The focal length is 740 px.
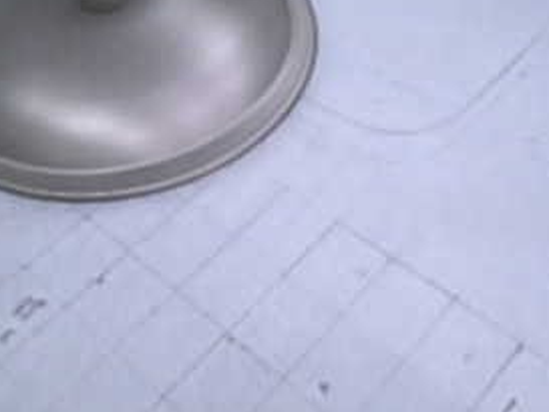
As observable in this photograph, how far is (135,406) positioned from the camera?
188 millimetres

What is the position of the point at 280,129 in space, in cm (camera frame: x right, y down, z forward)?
(0.2, -2.5, 24.3)

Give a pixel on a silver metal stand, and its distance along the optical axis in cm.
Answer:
(99,29), 24.4 cm

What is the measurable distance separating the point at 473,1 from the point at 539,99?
0.173 ft

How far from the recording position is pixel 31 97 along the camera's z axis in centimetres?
23.3

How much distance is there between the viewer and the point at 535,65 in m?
0.259

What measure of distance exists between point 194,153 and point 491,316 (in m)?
0.099

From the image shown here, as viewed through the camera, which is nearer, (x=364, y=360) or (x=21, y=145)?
(x=364, y=360)

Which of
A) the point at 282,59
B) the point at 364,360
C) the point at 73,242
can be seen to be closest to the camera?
the point at 364,360

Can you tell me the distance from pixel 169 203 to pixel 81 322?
1.79 inches

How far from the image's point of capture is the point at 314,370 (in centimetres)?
19.4

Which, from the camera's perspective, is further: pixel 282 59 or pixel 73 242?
pixel 282 59

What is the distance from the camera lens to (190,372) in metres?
0.193

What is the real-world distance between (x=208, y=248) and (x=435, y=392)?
73 millimetres

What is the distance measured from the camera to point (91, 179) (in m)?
0.227

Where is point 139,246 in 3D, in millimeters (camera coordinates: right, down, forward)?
(-40, 12, 216)

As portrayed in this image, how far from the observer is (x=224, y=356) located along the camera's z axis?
7.71 inches

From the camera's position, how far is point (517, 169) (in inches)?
9.15
